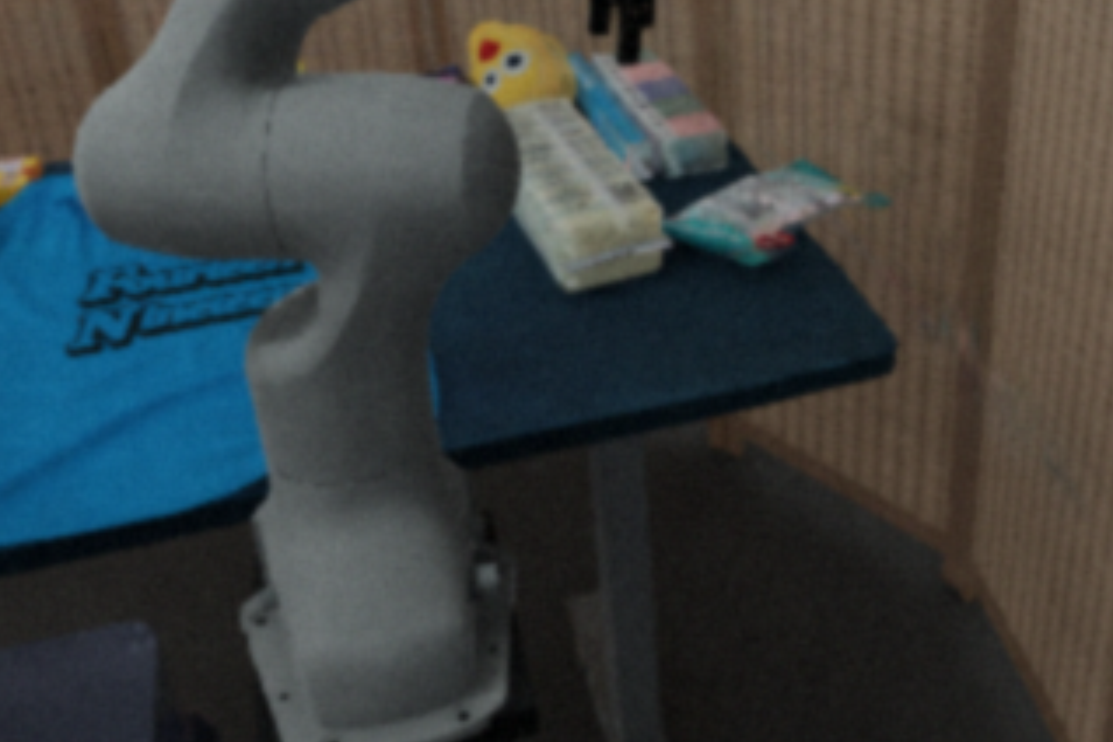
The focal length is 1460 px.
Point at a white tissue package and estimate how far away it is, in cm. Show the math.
Pixel: (607, 215)
Opposite edges: (522, 227), (622, 162)
Span in pixels = sqrt((622 - 522)^2 + (227 - 162)^2) = 119 px
Actual span: about 12.1 cm
Depth = focal length * actual span / span in pixels = 1460 * 12.1 / 119 = 148.5 cm
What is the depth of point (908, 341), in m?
2.07
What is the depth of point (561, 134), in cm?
154.8
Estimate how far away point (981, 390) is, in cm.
197.8
